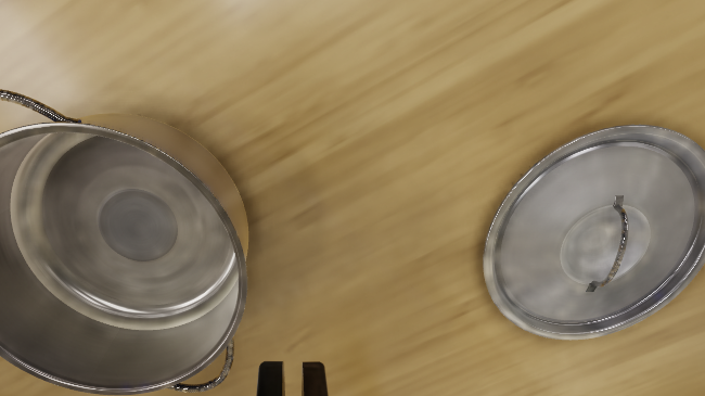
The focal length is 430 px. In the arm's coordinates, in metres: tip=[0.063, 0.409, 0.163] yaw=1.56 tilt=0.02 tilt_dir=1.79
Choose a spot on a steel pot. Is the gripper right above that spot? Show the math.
Steel pot: at (112, 275)
Where the gripper would land: (291, 242)
Offset right in the picture ≈ -0.096 m
Offset up in the picture ≈ -0.018 m
Picture right, in the arm's axes = (cos(yaw), sin(yaw)) = (cos(1.56), sin(1.56)) = (0.011, 1.000)
Picture up, in the arm's axes = (-sin(yaw), cos(yaw)) = (-1.000, 0.011)
Move = offset right × picture right + offset up × picture up = -0.096 × (0.011, 1.000) + (-0.018) × (-1.000, 0.011) = (0.017, -0.096) m
New position = tip + move = (0.063, 0.409) + (0.017, -0.096) = (0.080, 0.313) m
Distance to move = √(0.017² + (-0.096)²) = 0.097 m
Lined up (within 0.02 m)? 0.097 ≥ 0.02, so no
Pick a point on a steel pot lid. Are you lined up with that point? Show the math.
Steel pot lid: at (572, 222)
Where the gripper would land: (291, 242)
Offset right in the picture ≈ 0.142 m
Offset up in the picture ≈ 0.013 m
Picture right, in the arm's axes = (cos(yaw), sin(yaw)) = (cos(1.56), sin(1.56)) = (0.011, 1.000)
Picture up, in the arm's axes = (-sin(yaw), cos(yaw)) = (-1.000, 0.011)
Move = offset right × picture right + offset up × picture up = 0.142 × (0.011, 1.000) + 0.013 × (-1.000, 0.011) = (-0.011, 0.142) m
New position = tip + move = (0.063, 0.409) + (-0.011, 0.142) = (0.052, 0.551) m
Distance to move = √((-0.011)² + 0.142²) = 0.142 m
Lined up (within 0.02 m)? 0.142 ≥ 0.02, so no
